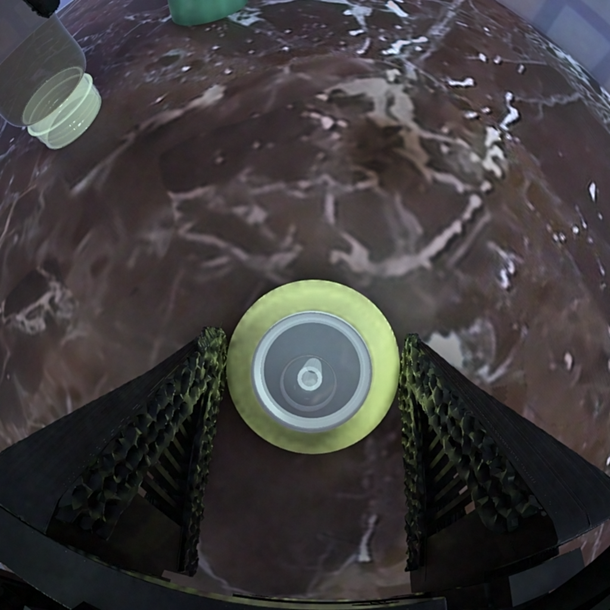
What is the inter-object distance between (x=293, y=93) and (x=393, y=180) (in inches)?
2.82

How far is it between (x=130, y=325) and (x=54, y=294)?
55mm

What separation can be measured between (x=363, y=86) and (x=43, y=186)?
197 mm

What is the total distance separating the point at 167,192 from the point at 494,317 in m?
0.159

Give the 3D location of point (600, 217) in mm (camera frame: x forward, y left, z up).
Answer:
(126, -186, 55)

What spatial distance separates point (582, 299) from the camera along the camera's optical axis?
0.120 metres

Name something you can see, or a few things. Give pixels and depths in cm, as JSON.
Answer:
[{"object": "translucent bottle teat", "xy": [325, 391], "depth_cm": 5.9}]

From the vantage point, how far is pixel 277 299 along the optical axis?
0.098 meters

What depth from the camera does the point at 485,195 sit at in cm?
12.7

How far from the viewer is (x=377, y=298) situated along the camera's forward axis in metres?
0.121

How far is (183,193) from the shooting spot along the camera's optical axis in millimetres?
128

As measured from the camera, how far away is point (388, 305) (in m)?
0.121

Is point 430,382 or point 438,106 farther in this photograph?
point 438,106

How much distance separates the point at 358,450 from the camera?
11.3 cm

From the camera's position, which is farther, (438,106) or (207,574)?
(438,106)

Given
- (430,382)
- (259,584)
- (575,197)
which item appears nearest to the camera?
(430,382)

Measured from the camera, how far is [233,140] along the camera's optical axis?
0.131 m

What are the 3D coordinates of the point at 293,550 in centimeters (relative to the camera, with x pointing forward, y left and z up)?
(10.7, 0.5, -10.9)
